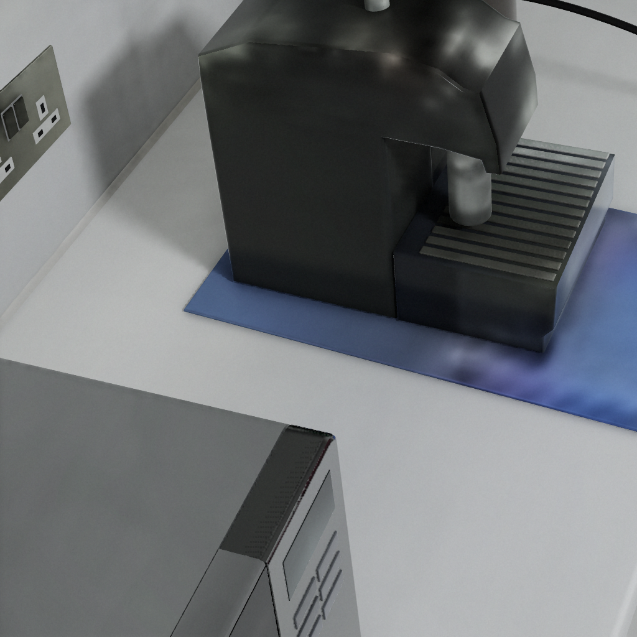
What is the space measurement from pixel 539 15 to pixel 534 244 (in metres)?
0.468

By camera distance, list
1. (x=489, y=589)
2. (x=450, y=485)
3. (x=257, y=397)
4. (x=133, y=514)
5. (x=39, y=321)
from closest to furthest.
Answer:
(x=133, y=514)
(x=489, y=589)
(x=450, y=485)
(x=257, y=397)
(x=39, y=321)

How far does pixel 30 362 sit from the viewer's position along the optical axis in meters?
1.279

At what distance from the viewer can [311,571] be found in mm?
849

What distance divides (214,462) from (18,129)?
1.759 feet

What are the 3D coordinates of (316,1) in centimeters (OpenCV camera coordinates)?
(-0.2, -24.1, 117.0)

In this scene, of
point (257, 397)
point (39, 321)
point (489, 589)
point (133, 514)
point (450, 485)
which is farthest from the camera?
point (39, 321)

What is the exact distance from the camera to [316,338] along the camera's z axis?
126.4 centimetres

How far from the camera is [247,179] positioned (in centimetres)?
123.4

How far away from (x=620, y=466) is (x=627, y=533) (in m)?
0.063

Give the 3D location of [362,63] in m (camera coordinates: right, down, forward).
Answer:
(0.032, -0.184, 1.108)

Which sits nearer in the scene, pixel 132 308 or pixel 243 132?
pixel 243 132

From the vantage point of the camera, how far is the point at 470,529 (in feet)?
3.634

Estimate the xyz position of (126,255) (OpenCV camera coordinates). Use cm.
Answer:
(-17.1, -5.6, 137.1)

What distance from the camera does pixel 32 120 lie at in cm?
129.6

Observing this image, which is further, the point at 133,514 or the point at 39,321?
the point at 39,321

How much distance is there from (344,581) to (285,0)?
0.481m

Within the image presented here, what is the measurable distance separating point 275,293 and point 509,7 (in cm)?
39.1

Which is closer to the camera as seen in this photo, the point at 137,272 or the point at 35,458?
the point at 35,458

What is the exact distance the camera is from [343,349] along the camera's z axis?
4.107 ft

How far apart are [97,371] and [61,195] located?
0.190 m

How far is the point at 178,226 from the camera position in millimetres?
1396

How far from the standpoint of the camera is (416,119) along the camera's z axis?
44.17 inches
